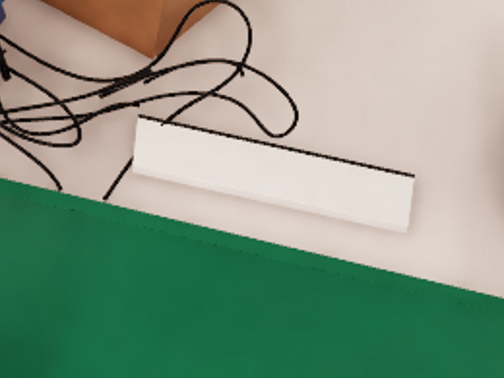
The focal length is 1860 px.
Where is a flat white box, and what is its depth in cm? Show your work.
Pixel: (307, 169)
Edge pixels: (133, 142), (410, 204)
Span in pixels = √((410 - 133)² + (204 - 142)²) = 284 px
True span ≈ 27.9 cm
Distance from the camera = focal length × true span / span in pixels = 1860 × 27.9 / 284 = 182.7 cm
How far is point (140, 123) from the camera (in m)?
1.884
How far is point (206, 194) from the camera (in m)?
1.834
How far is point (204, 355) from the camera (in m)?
1.666
